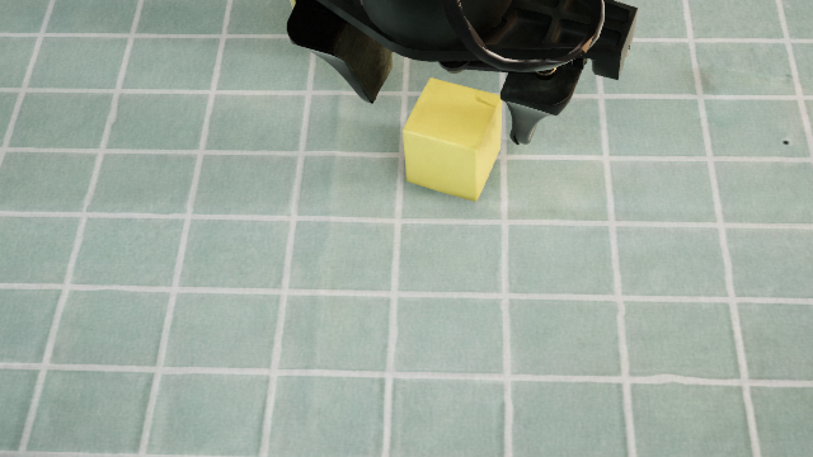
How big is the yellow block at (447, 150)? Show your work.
Real size ≈ 4.8 cm
Edges: (436, 190), (466, 86)
Size in the image = √((466 − 436)² + (190 − 86)²) = 108 px
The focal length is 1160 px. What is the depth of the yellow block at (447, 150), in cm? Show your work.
Distance = focal length × real size / size in the image = 1160 × 4.8 / 108 = 51.6 cm
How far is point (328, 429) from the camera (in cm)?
45.2
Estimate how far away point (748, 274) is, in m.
0.491
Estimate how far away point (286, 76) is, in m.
0.571
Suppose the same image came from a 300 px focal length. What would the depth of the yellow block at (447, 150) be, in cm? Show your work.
Distance = focal length × real size / size in the image = 300 × 4.8 / 108 = 13.3 cm
